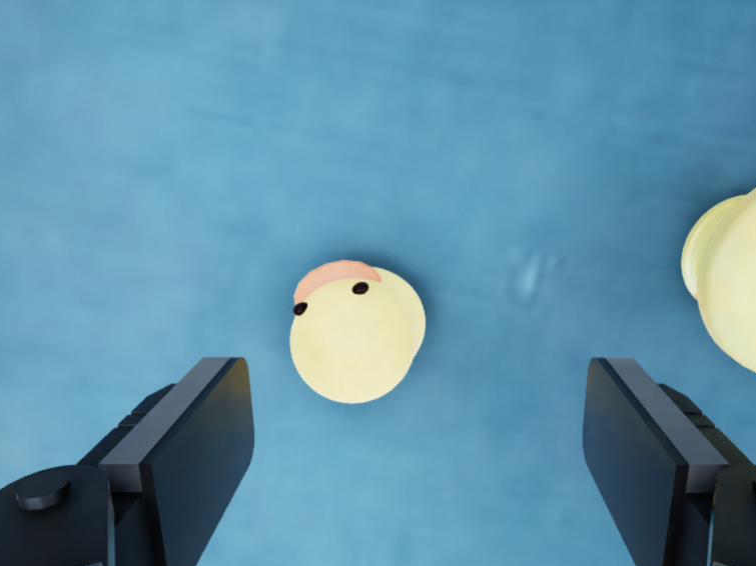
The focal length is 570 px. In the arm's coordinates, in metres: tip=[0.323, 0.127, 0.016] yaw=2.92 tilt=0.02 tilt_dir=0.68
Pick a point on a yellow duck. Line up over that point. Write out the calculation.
Yellow duck: at (333, 353)
Going straight down, the gripper lands at: (421, 328)
Gap right in the picture: about -0.019 m
Gap up in the picture: about 0.003 m
Picture right, in the arm's axes = (cos(yaw), sin(yaw)) = (cos(2.92), sin(2.92)) = (-0.976, 0.220)
Picture up, in the arm's axes = (-sin(yaw), cos(yaw)) = (-0.220, -0.976)
Move = gap right * picture right + gap up * picture up = -0.019 * (-0.976, 0.220) + 0.003 * (-0.220, -0.976) = (0.018, -0.007) m
Goal = tip + move = (0.323, 0.127) + (0.018, -0.007) = (0.341, 0.120) m
Length of the move = sqrt(0.018^2 + (-0.007)^2) = 0.019 m
Lined up before moving (within 0.02 m)? 0.019 < 0.02, so yes
